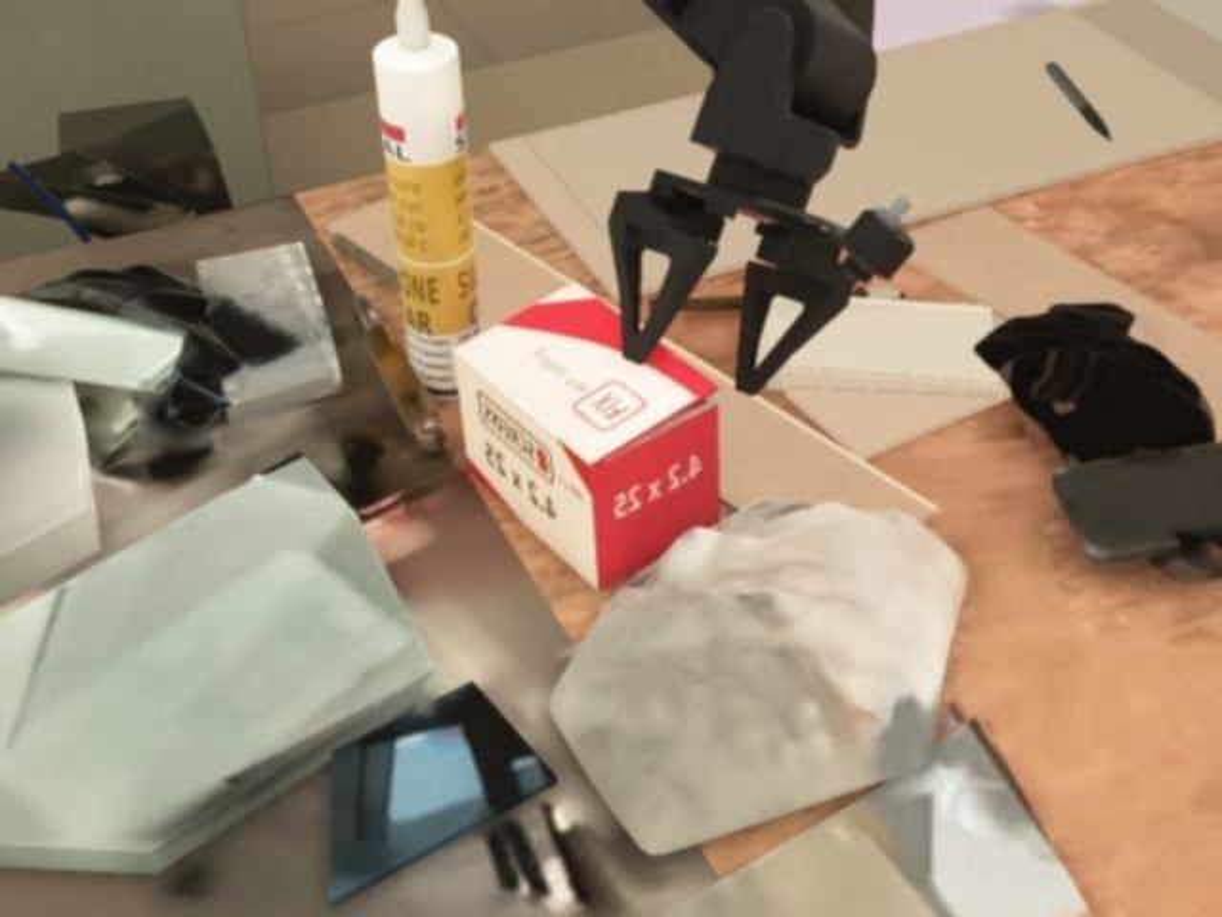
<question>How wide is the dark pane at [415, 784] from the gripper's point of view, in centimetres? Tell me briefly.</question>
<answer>I'd put it at 10.3cm.</answer>
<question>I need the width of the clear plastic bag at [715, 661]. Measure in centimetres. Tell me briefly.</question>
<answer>About 22.2cm, judging by the image.</answer>
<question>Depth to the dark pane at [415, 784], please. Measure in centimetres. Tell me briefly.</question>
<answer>84.0cm, roughly.</answer>
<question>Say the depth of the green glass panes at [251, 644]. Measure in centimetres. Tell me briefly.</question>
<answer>About 90.3cm.</answer>
